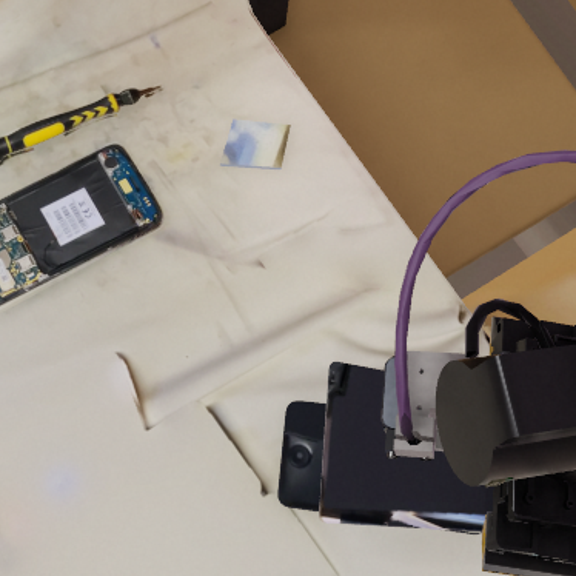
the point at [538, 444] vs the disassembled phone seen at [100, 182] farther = The disassembled phone seen at [100, 182]
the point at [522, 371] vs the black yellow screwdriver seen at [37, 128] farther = The black yellow screwdriver seen at [37, 128]
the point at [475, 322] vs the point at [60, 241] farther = The point at [60, 241]
